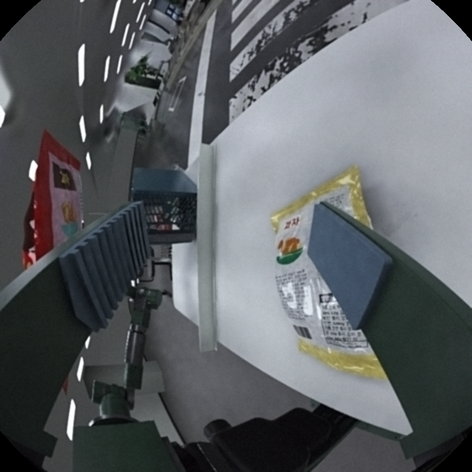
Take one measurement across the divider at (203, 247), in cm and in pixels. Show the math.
True size ≈ 4.9 cm
Endpoints: (196, 247), (215, 247)
Size in pixels = 215 - 196 = 19 px
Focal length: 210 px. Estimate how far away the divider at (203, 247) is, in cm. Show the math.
Distance from the camera = focal length * true size / size in pixels = 210 * 4.9 / 19 = 54.2 cm
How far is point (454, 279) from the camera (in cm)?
12.3
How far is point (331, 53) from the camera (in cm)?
23.0
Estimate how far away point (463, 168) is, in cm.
11.1
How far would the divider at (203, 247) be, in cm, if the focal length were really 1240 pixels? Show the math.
Distance from the camera = focal length * true size / size in pixels = 1240 * 4.9 / 19 = 319.8 cm
